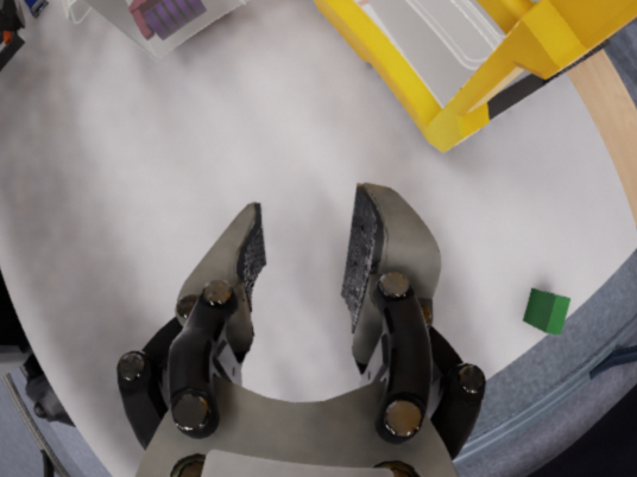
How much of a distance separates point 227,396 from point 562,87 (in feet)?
0.883

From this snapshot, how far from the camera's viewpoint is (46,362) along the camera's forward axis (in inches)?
8.04

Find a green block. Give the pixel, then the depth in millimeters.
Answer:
[546,313], 159 millimeters

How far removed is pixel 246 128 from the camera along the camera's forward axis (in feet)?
0.620

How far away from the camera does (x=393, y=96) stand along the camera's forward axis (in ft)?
0.602

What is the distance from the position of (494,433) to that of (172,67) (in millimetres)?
1147

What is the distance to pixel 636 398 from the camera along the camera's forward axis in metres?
0.723

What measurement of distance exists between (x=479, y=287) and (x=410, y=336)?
0.139m

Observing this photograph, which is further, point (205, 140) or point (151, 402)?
point (205, 140)

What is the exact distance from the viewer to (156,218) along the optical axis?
7.62 inches

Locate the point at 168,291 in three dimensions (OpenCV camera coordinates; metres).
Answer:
(-0.096, 0.034, 0.194)

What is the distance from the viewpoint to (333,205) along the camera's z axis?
0.187m

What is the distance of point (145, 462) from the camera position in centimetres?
5.2

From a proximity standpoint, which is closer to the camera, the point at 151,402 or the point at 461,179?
the point at 151,402

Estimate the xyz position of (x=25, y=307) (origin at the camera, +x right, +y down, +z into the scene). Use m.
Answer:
(-0.257, 0.063, 0.204)

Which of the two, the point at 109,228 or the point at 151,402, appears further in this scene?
the point at 109,228

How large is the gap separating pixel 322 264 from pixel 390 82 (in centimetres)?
11.1

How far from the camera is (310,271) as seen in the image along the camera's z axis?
189 mm
